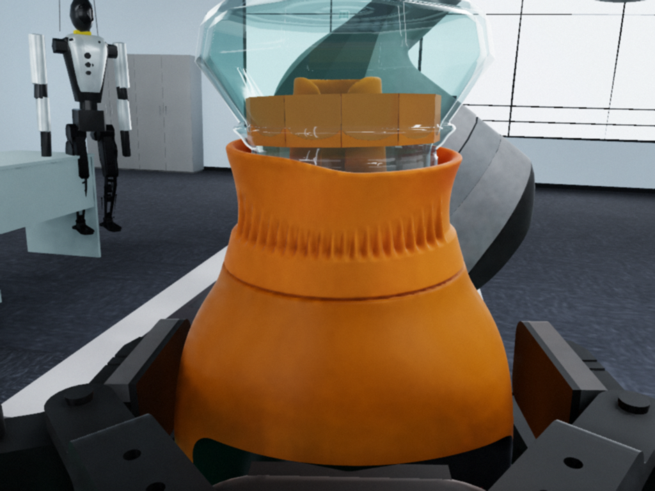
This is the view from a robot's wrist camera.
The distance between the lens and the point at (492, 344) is 12 centimetres.
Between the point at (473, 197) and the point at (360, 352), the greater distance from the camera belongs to the point at (473, 197).
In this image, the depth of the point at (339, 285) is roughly 10 centimetres.
